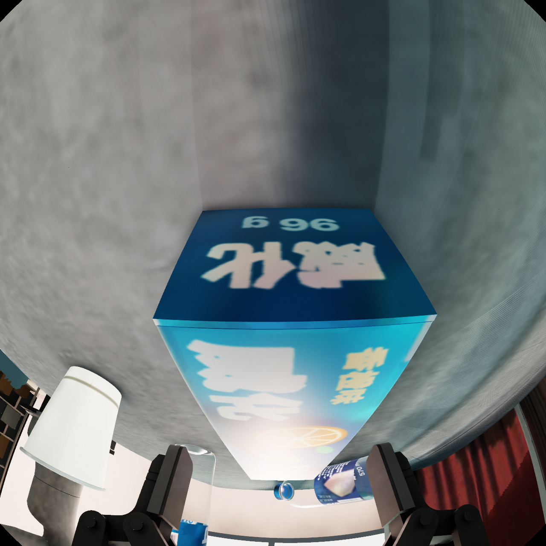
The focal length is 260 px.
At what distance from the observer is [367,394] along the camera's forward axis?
0.060 metres

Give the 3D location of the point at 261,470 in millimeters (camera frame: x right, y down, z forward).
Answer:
(-7, 129, 132)

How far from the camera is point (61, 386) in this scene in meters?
0.133

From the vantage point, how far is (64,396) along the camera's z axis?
12.5cm

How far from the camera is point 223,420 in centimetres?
7.2

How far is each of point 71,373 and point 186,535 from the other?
0.675 ft

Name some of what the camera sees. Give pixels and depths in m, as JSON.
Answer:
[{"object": "blue box", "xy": [300, 338], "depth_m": 0.045}]

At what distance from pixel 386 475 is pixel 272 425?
0.056 meters

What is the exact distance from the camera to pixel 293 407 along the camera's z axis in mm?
64

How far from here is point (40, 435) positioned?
9.3 cm

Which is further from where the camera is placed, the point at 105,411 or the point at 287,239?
the point at 105,411

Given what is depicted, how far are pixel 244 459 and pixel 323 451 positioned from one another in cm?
4.3

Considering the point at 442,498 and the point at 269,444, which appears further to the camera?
the point at 442,498

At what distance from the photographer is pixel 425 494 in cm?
46.2

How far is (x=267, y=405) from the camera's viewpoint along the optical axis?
6.4cm

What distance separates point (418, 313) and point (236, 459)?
4.85 inches

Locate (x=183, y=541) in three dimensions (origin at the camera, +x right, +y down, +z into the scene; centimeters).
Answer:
(-9.2, 27.7, 14.6)
